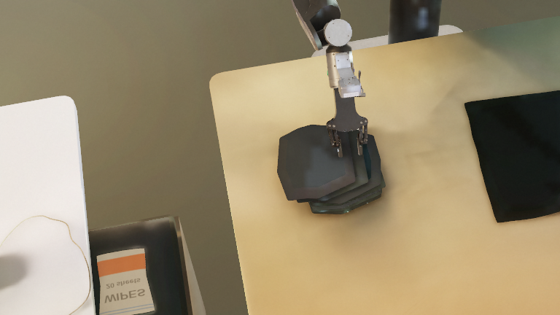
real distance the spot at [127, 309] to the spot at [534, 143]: 3 ft
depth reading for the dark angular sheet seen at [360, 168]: 8 ft
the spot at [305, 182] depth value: 8 ft
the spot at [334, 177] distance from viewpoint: 8 ft
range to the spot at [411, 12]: 9 ft
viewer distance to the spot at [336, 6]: 8 ft
